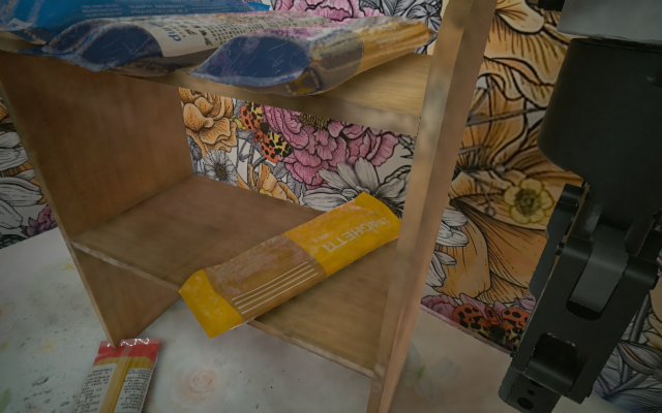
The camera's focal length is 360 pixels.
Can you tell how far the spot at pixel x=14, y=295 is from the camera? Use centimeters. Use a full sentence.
From the lens, the spot at pixel x=14, y=295 is about 61.2 cm away.
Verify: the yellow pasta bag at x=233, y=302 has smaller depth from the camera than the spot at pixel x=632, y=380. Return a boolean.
True
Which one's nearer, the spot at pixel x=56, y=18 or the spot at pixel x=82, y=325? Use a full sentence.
Between the spot at pixel x=56, y=18 and the spot at pixel x=82, y=325, the lens is nearest to the spot at pixel x=56, y=18.
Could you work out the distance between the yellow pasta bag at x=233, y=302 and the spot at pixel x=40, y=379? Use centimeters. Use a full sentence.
The real-world distance between the yellow pasta bag at x=233, y=302 and the spot at pixel x=40, y=379 is approximately 37.9 cm.
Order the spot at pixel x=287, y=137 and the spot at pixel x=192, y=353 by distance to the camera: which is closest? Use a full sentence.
Of the spot at pixel x=192, y=353 and the spot at pixel x=287, y=137, the one nearer the lens is the spot at pixel x=192, y=353.
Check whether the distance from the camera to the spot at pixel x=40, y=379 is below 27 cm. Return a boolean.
False
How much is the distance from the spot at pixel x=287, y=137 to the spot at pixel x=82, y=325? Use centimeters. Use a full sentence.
The straight-line distance between the spot at pixel x=287, y=137 and the spot at pixel x=82, y=325 is 46.7 cm.
